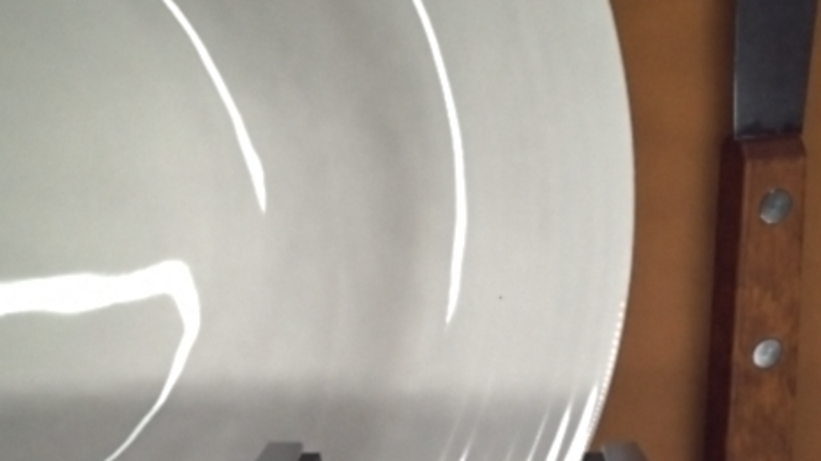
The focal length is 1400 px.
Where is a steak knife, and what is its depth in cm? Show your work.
Pixel: (768, 267)
Endpoints: (711, 292), (801, 297)
Size in the image = √((801 − 711)² + (297 − 292)²) = 90 px
Actual size ≈ 1.5 cm
Depth = focal length × actual size ÷ size in the image = 1400 × 1.5 ÷ 90 = 23.3 cm
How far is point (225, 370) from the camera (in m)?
0.218
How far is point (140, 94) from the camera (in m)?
0.196
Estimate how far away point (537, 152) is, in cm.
18.8
